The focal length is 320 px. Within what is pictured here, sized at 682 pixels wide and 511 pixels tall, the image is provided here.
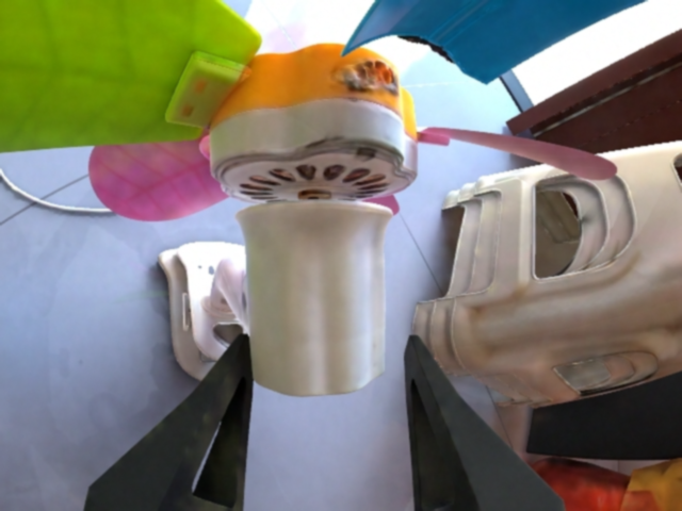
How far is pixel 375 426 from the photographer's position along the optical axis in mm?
357

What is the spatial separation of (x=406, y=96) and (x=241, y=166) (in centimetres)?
6.3

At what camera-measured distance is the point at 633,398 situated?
0.38m

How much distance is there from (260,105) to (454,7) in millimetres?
55

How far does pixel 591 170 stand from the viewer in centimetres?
12.1

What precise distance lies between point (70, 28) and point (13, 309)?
30.2 centimetres

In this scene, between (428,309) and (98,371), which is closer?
(98,371)

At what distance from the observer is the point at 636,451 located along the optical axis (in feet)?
1.04

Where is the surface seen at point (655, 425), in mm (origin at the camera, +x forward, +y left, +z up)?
(308, -571, -308)

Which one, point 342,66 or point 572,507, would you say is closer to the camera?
point 342,66

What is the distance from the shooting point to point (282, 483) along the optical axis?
0.28 m

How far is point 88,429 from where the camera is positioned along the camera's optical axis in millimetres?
197

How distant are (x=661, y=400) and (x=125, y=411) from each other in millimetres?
802

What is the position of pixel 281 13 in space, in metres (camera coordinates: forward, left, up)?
(0.445, 0.106, 0.433)

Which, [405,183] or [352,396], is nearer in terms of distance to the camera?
[405,183]

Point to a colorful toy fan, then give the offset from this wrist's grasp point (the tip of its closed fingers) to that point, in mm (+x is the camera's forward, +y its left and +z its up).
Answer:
[175,152], offset (22, 75, 82)

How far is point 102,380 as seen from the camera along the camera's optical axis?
0.720ft

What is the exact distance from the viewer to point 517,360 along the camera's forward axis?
0.31m
